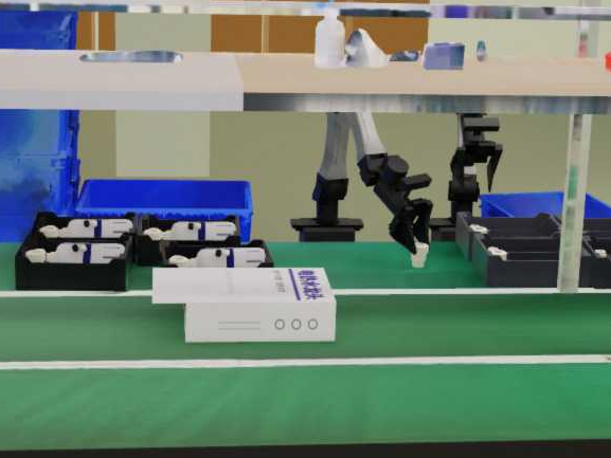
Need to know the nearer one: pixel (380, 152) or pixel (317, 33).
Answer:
Pixel (317, 33)
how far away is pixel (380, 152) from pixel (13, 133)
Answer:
0.95 meters
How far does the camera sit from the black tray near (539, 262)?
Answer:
3.34 meters
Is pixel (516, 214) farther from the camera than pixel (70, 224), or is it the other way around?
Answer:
Pixel (516, 214)
